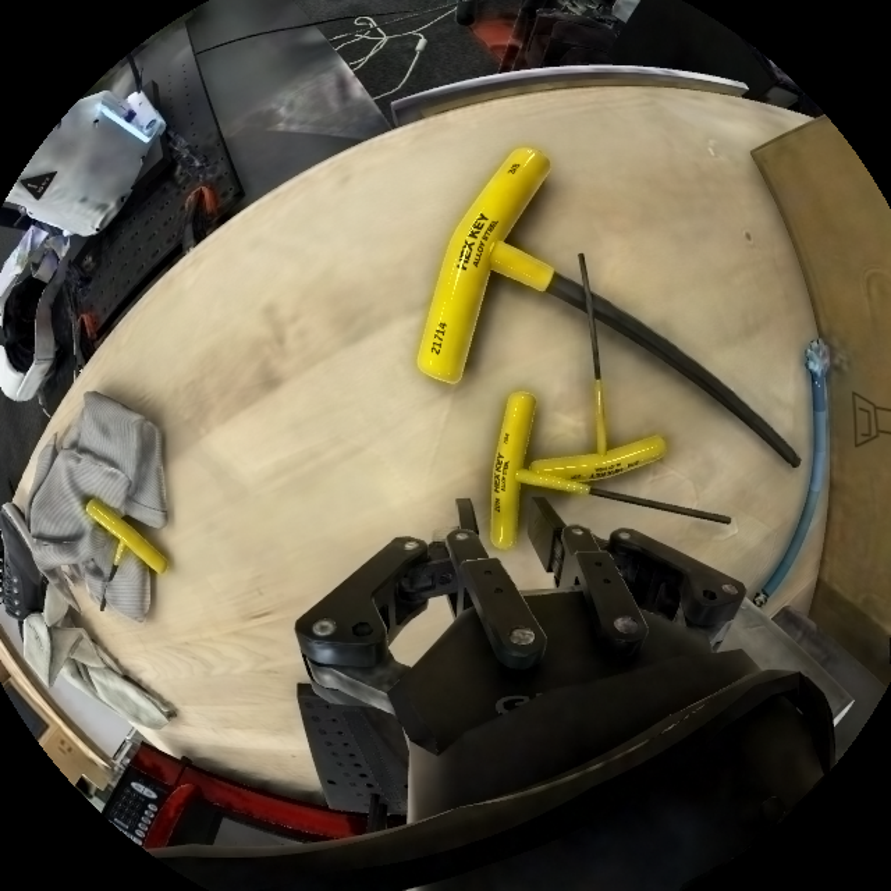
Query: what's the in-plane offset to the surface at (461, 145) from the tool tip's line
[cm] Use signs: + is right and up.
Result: (-1.7, 19.7)
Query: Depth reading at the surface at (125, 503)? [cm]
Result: 16.9
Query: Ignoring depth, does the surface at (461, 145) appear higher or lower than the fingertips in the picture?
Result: Higher.
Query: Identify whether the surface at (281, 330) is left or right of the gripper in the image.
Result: left
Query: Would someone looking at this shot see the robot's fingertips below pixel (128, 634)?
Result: No.
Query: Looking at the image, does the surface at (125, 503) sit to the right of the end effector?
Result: No.
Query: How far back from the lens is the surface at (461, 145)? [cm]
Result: 13.8
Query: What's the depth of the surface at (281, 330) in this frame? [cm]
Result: 15.9
